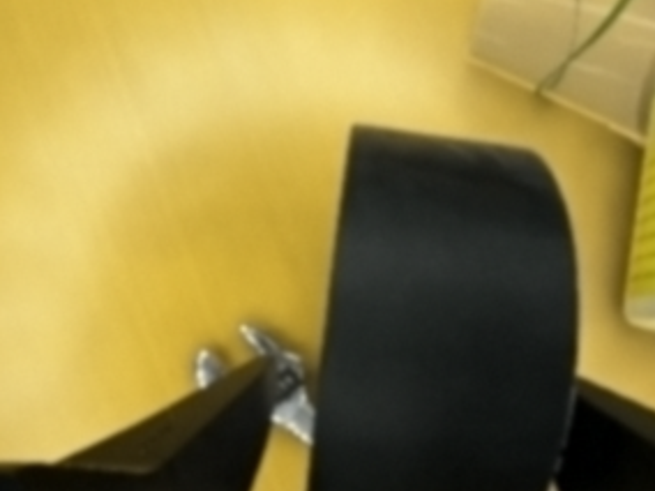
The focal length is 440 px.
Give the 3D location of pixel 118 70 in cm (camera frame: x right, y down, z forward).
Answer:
(-9.2, -7.6, 21.9)

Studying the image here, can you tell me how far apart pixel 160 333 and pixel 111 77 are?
0.385 ft

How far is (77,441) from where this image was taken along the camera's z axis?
0.187 meters

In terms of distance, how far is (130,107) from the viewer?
216 mm

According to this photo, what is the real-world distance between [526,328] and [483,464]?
0.091ft

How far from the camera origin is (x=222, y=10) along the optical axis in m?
0.228

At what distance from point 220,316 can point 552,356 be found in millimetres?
154

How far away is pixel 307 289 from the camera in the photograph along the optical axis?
20.5 cm

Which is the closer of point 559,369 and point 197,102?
point 559,369

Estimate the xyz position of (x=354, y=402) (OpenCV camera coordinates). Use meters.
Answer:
(0.005, 0.030, 0.078)

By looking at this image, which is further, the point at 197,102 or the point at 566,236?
the point at 197,102

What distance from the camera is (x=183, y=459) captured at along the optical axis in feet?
0.203

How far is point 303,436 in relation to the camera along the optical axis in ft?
0.606

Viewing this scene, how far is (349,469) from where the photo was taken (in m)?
0.079

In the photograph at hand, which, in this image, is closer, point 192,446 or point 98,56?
point 192,446

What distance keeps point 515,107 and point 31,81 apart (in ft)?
0.743

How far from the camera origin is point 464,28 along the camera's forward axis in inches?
9.27

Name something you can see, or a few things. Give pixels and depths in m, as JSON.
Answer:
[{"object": "black tape roll", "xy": [448, 227], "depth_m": 0.087}]
